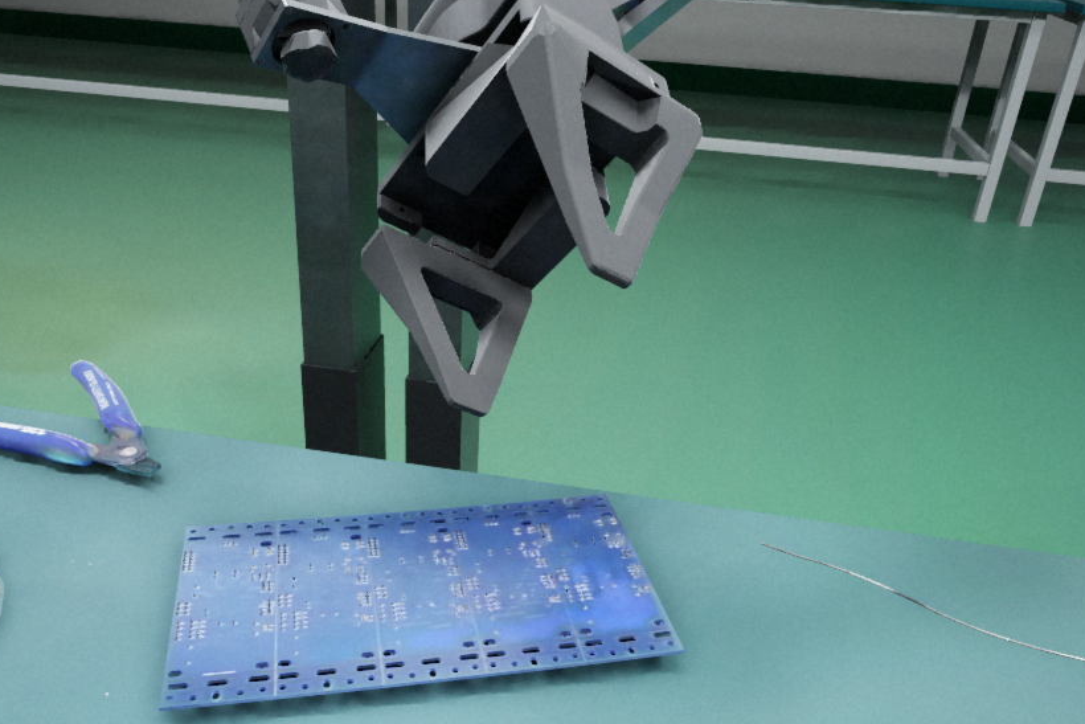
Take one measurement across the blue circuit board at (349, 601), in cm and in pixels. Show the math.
Physical size ≈ 18.8 cm
Endpoints: (172, 619), (645, 571)
Size in pixels = √((645 − 172)² + (619 − 571)²) = 475 px
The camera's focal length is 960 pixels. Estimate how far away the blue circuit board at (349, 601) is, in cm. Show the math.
Depth = focal length × physical size / size in pixels = 960 × 18.8 / 475 = 38.0 cm
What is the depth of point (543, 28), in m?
0.286
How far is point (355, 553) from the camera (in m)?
0.402
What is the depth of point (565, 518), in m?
0.431
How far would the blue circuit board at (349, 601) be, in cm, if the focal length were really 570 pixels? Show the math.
Depth = focal length × physical size / size in pixels = 570 × 18.8 / 475 = 22.6 cm
